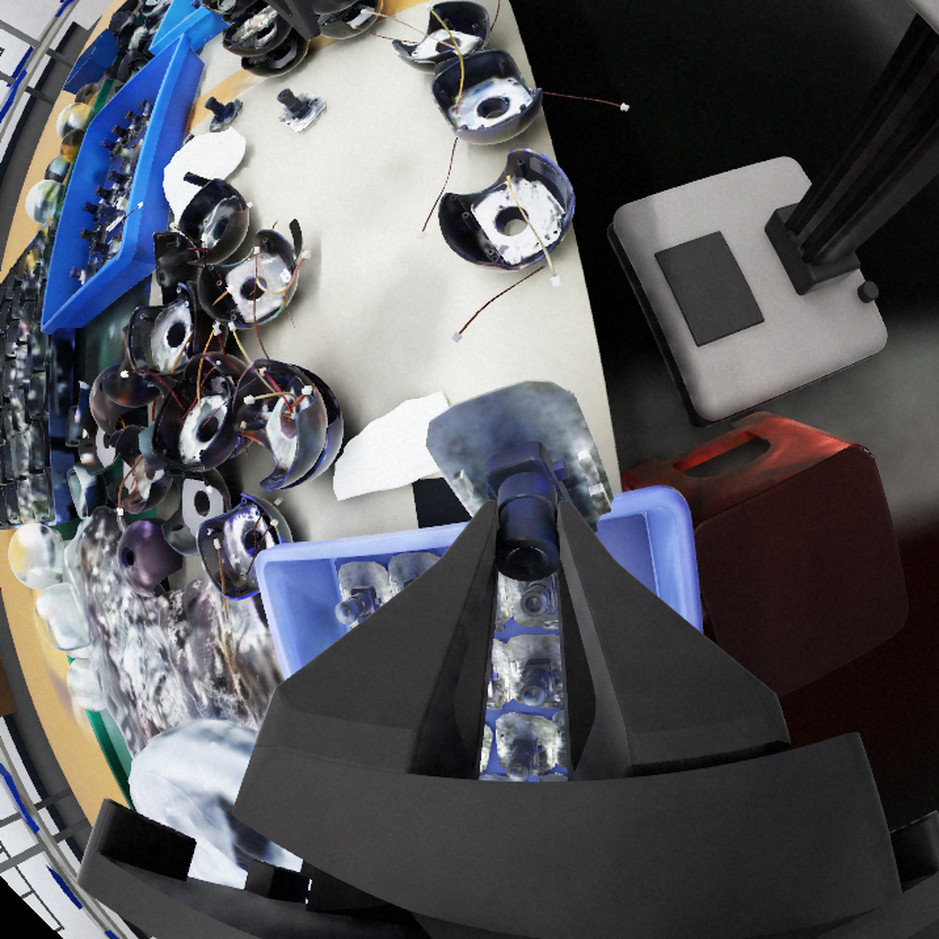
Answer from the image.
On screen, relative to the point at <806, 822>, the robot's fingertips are higher.
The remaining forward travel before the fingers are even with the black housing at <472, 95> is 300 mm.
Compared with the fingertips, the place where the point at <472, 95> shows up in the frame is higher.
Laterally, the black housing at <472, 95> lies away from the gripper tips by 44 mm to the left.
